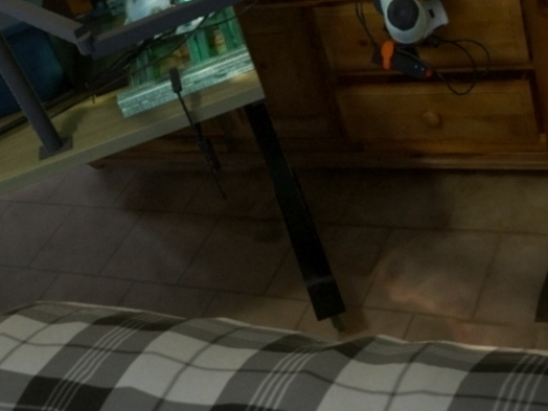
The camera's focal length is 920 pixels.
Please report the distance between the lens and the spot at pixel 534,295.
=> 216 centimeters
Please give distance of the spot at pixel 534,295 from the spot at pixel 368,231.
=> 53 centimeters
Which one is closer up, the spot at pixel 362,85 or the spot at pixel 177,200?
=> The spot at pixel 362,85
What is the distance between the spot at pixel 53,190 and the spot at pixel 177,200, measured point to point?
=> 53 centimeters
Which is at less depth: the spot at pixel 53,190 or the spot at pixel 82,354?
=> The spot at pixel 82,354
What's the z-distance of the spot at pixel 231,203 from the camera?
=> 282 centimeters
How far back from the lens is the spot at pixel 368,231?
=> 252 centimeters
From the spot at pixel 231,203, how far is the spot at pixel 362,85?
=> 61 centimeters
